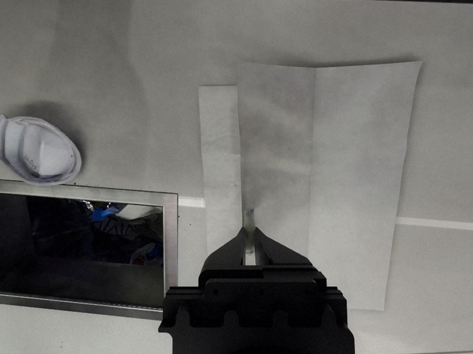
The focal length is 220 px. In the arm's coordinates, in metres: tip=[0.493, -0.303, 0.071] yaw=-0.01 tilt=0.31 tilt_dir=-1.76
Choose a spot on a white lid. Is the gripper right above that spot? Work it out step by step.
White lid: pixel (44, 144)
Spot straight below the gripper: (250, 203)
Offset right in the image ≈ -0.219 m
Offset up in the image ≈ 0.069 m
Image right, in the arm's axes = (cos(yaw), sin(yaw)) = (cos(-0.01), sin(-0.01)) = (1.000, -0.010)
Image up, in the arm's axes = (-sin(yaw), cos(yaw)) = (0.010, 1.000)
Move = offset right × image right + offset up × image up = -0.219 × (1.000, -0.010) + 0.069 × (0.010, 1.000) = (-0.218, 0.071) m
Goal = tip + move = (0.493, -0.303) + (-0.218, 0.071) = (0.275, -0.232) m
Length of the move = √((-0.218)² + 0.071²) = 0.229 m
Lined up (within 0.02 m)? 0.229 ≥ 0.02, so no
